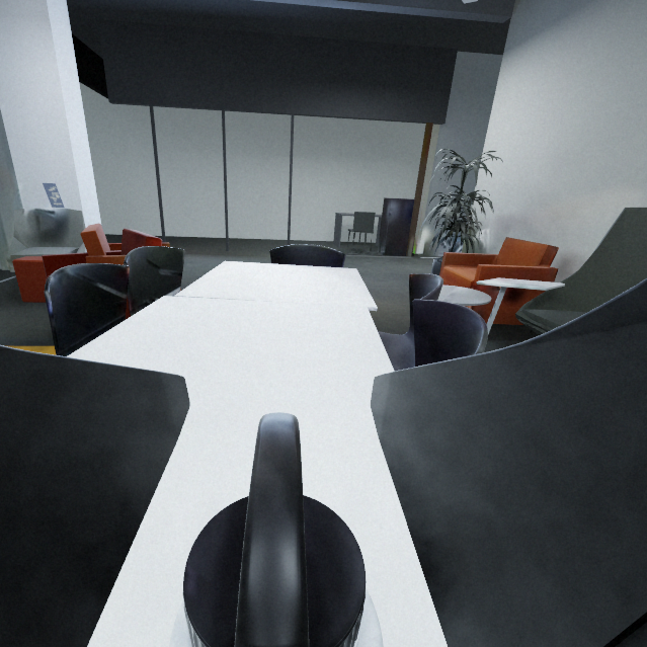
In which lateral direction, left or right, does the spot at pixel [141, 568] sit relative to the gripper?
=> left
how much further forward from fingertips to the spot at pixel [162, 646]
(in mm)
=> about 33 mm
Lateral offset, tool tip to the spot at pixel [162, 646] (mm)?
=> 111 mm left
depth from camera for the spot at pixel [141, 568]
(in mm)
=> about 366 mm
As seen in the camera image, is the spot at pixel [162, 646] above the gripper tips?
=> no
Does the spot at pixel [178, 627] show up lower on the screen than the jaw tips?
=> yes
